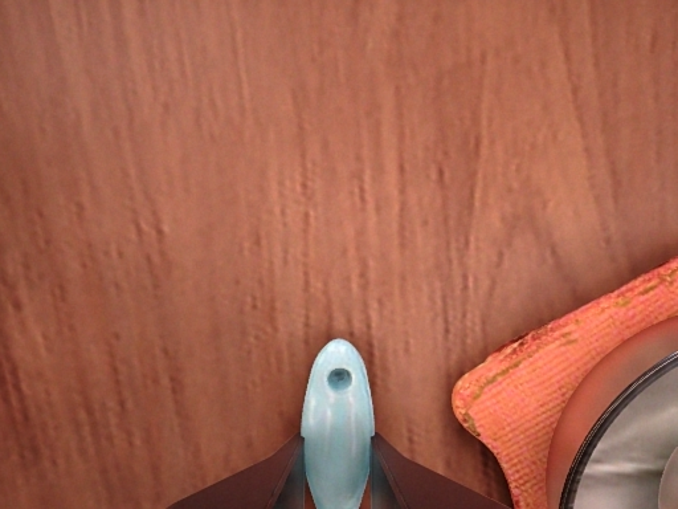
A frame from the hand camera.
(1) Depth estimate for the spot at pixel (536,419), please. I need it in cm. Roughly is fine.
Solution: 19 cm
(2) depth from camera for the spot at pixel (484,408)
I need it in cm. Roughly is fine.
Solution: 19 cm
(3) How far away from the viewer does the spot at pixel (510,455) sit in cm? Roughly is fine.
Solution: 19 cm
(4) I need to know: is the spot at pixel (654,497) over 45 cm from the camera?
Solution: No
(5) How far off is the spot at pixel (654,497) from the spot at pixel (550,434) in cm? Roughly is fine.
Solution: 3 cm
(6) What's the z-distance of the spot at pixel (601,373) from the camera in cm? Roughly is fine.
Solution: 18 cm
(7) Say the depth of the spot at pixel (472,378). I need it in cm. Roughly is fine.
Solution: 19 cm
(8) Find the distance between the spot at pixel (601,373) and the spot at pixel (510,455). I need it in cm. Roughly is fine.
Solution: 4 cm
